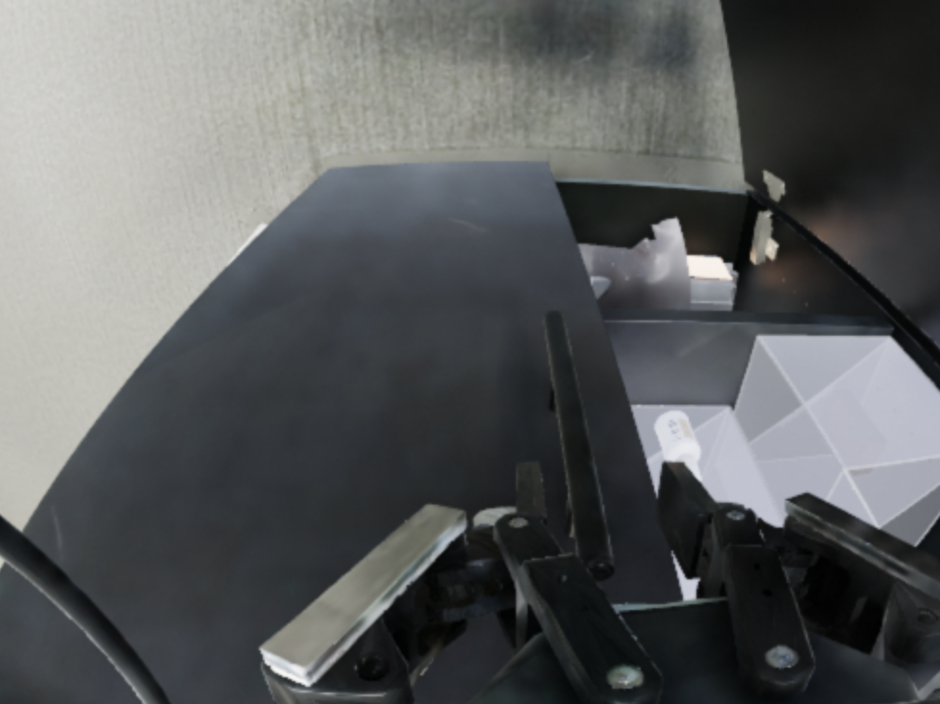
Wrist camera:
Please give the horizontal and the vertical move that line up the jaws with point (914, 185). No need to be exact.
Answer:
right by 29 centimeters and up by 15 centimeters
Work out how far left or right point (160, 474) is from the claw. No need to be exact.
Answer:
left by 20 centimeters
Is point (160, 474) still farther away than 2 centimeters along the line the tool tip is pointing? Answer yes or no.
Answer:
yes
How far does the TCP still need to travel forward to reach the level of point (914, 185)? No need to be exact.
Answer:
19 centimeters
